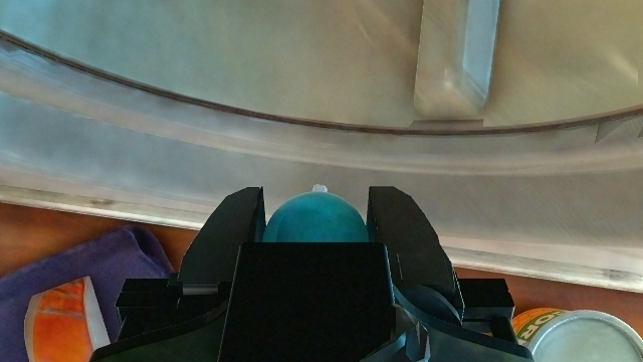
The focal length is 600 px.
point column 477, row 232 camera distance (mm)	250
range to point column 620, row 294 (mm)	354
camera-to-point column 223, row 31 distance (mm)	261
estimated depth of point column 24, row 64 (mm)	209
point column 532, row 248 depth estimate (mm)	260
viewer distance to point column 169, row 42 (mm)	250
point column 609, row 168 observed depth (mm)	211
